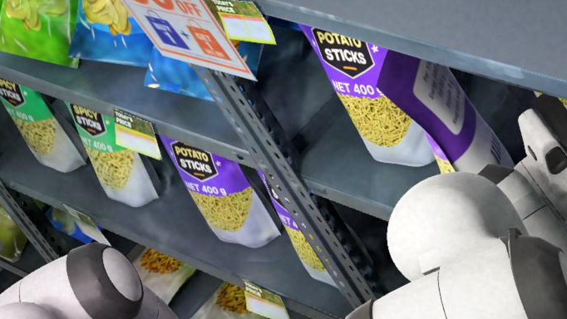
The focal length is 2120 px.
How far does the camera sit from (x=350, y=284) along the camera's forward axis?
117.83 inches

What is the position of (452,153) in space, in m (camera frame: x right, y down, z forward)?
(0.199, -0.007, 2.489)

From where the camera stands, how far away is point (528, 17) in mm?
2198

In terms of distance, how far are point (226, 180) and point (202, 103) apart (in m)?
0.28

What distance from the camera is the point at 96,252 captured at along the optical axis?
2.30m

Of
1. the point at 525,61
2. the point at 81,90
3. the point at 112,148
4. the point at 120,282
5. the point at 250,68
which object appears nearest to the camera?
the point at 525,61

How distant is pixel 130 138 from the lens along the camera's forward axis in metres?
3.15

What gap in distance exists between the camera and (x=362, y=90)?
104.86 inches

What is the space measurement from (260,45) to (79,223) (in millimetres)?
862

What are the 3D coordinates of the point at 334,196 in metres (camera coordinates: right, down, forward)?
(0.067, 0.049, 2.791)

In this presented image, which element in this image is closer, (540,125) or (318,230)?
(540,125)

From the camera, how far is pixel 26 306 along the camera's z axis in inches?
88.24

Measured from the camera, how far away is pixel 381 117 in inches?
105.32

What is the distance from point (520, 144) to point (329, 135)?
1.002 feet

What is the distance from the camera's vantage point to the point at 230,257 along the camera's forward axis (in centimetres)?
339.4

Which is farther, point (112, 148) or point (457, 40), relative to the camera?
point (112, 148)

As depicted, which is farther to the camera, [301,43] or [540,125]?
[301,43]

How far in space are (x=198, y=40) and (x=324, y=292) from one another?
0.67 meters

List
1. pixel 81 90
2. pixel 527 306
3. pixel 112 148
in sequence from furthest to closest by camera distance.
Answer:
pixel 112 148
pixel 81 90
pixel 527 306

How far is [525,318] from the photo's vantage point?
1748 millimetres

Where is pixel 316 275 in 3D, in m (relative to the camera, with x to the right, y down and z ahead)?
(0.050, 0.177, 3.234)

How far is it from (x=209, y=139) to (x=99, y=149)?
2.101 ft

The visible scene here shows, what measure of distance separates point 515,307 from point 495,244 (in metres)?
0.07
